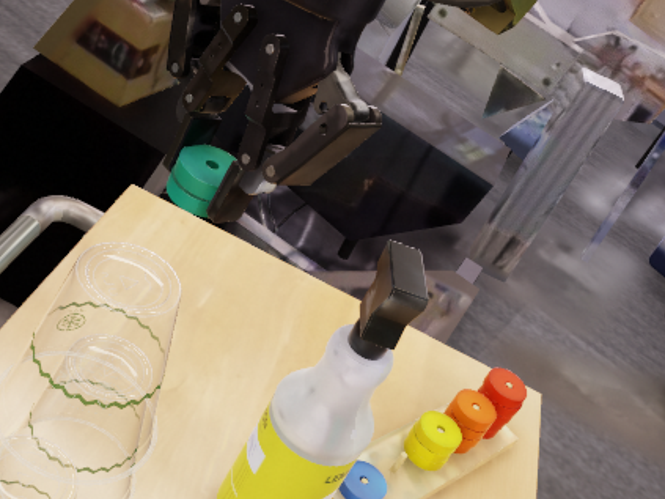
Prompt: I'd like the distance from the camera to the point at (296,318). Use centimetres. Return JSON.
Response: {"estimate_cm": 84.1}

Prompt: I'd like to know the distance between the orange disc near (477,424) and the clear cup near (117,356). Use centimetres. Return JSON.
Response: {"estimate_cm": 38.8}

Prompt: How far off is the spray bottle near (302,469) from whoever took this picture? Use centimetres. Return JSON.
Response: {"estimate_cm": 57.0}

